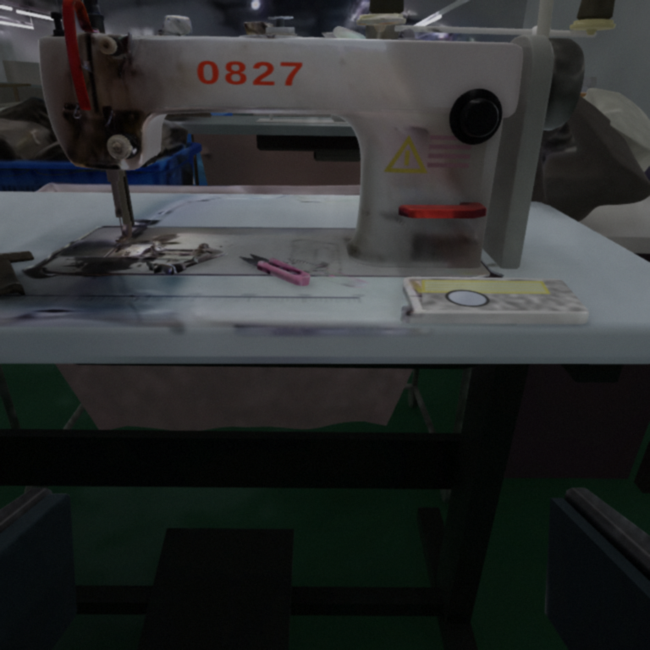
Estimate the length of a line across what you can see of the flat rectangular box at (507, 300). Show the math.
Real size ~ 15.9 cm
Edges: (402, 299), (580, 301)
Size in the image = sqrt((580 - 402)**2 + (301 - 299)**2) = 178 px
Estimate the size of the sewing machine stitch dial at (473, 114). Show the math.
Real size ~ 5.0 cm
Edges: (457, 98), (493, 134)
Size in the image = sqrt((493 - 457)**2 + (134 - 98)**2) = 51 px
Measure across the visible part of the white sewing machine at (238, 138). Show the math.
Real size ~ 48.3 cm
Edges: (56, 137), (541, 140)
Size in the image = sqrt((541 - 56)**2 + (140 - 137)**2) = 485 px
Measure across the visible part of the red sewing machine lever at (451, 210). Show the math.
Real size ~ 8.8 cm
Edges: (398, 210), (486, 210)
Size in the image = 486 - 398 = 88 px
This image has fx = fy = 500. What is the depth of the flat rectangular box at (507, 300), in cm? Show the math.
Distance = focal length * real size / size in the image = 500 * 15.9 / 178 = 44.7 cm
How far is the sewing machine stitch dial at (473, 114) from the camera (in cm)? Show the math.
Distance = focal length * real size / size in the image = 500 * 5.0 / 51 = 49.0 cm
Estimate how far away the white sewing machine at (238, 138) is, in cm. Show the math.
Distance = focal length * real size / size in the image = 500 * 48.3 / 485 = 49.8 cm
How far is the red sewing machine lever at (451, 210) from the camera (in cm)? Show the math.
Distance = focal length * real size / size in the image = 500 * 8.8 / 88 = 50.0 cm
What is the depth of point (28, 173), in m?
1.51
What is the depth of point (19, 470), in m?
0.87
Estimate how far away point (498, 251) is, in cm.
54.8
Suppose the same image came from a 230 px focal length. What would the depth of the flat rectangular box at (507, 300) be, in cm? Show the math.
Distance = focal length * real size / size in the image = 230 * 15.9 / 178 = 20.5 cm
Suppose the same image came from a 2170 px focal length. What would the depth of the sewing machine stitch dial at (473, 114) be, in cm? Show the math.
Distance = focal length * real size / size in the image = 2170 * 5.0 / 51 = 212.7 cm
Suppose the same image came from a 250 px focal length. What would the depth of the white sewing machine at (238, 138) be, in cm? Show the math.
Distance = focal length * real size / size in the image = 250 * 48.3 / 485 = 24.9 cm
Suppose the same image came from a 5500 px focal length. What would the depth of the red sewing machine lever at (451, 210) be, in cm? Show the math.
Distance = focal length * real size / size in the image = 5500 * 8.8 / 88 = 550.0 cm
